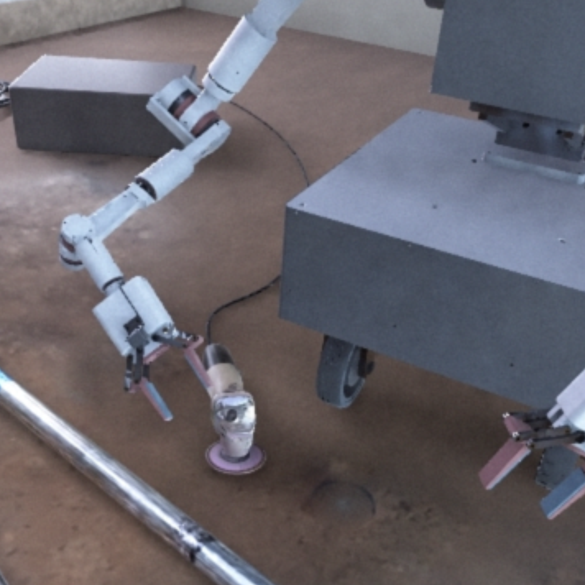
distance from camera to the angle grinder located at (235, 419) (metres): 1.11
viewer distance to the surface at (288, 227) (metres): 1.05
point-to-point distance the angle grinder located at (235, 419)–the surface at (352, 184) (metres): 0.40
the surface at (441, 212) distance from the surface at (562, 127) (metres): 0.20
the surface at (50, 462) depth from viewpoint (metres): 1.11
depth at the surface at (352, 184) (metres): 1.12
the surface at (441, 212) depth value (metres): 1.05
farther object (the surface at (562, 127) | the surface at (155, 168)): surface at (155, 168)
